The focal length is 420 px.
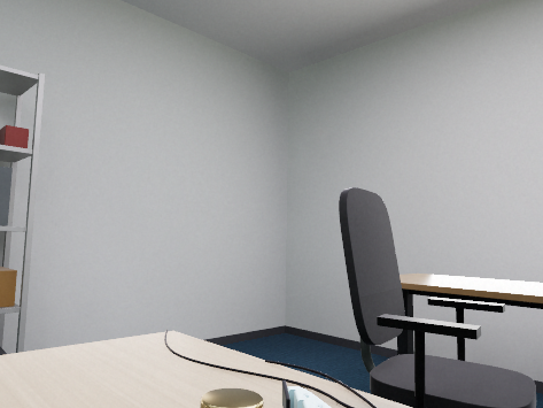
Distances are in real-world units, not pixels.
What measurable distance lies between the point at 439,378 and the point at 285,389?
1465 millimetres

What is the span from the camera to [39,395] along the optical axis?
0.54 metres

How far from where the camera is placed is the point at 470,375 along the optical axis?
4.882 ft

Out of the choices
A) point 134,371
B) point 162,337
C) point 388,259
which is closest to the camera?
point 134,371

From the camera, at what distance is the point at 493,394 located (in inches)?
51.33

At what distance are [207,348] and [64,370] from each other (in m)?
0.26

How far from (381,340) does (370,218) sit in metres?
0.44

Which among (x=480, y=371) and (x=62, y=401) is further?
(x=480, y=371)

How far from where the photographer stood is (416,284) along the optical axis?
79.23 inches

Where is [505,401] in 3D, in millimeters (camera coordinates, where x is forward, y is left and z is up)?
(1251, -651, -553)

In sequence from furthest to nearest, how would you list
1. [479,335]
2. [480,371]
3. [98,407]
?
[480,371], [479,335], [98,407]

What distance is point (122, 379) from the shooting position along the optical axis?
0.62 m

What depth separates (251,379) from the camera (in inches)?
25.44

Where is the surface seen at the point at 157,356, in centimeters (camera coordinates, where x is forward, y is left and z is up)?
(74.4, 20.2, -27.1)

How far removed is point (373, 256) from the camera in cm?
160.5

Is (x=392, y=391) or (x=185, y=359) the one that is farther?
(x=392, y=391)

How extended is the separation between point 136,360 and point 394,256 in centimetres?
131.2

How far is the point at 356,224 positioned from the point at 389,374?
0.51 m

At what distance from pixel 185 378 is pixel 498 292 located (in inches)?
60.95

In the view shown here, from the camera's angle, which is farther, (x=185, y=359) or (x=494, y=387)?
(x=494, y=387)

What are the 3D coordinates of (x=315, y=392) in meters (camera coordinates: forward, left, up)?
(0.606, -0.060, -0.264)

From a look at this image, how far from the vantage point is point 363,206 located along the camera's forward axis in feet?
5.31

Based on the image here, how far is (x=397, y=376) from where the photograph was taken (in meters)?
1.44
